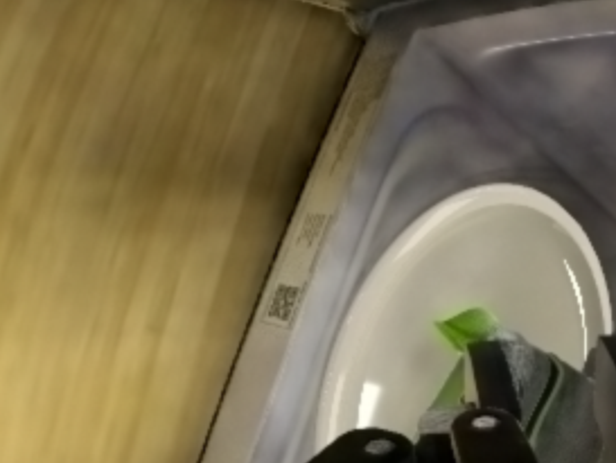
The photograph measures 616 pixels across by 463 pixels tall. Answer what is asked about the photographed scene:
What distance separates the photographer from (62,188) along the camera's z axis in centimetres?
28.5

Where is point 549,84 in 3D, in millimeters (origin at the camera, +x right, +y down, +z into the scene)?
(118, -74, 343)

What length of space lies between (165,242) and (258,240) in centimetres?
4.8

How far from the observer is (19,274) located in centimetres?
27.5

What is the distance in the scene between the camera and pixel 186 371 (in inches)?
12.70

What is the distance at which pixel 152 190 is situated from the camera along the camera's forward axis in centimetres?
30.9

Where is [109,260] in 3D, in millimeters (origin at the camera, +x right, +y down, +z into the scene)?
(-84, 11, 299)

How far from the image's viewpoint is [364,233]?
0.315 m

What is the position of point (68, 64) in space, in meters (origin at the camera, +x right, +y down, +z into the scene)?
(-0.098, -0.068, 0.283)

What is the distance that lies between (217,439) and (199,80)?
0.156m

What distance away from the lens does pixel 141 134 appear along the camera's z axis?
0.304 meters

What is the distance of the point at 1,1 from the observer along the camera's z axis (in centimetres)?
26.3

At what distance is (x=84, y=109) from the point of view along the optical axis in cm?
28.8

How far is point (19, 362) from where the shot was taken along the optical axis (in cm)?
27.6
